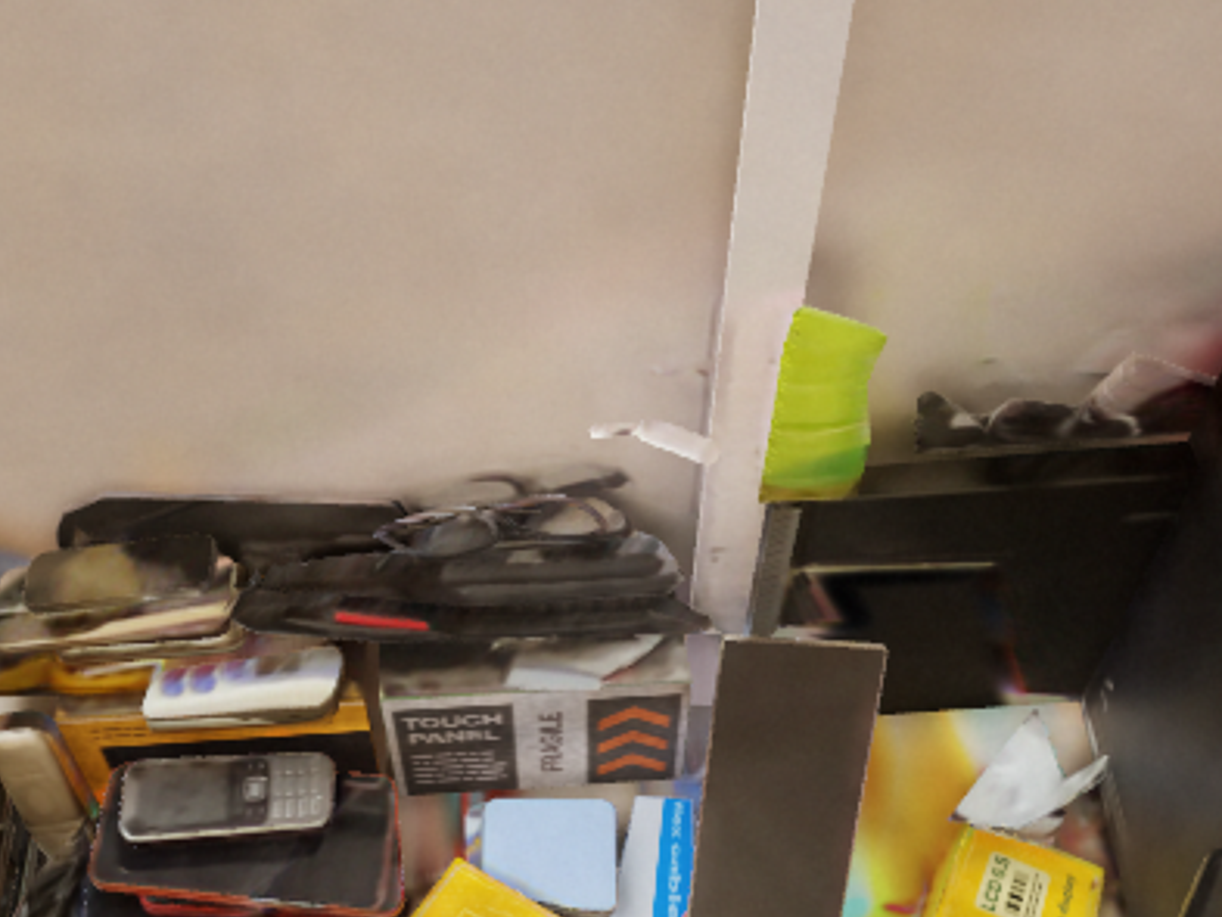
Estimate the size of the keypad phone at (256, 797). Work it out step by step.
Actual size ≈ 11.0 cm
Endpoints: (121, 804), (335, 794)
Apparent size = √((335 − 121)² + (804 − 794)²) = 214 px
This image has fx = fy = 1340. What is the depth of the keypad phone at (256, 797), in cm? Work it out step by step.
Distance = focal length × actual size ÷ apparent size = 1340 × 11.0 ÷ 214 = 68.9 cm
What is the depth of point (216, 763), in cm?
71.1
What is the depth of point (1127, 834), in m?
0.736
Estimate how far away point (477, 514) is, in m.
0.689
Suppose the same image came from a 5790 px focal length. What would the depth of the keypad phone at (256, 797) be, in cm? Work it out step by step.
Distance = focal length × actual size ÷ apparent size = 5790 × 11.0 ÷ 214 = 297.6 cm
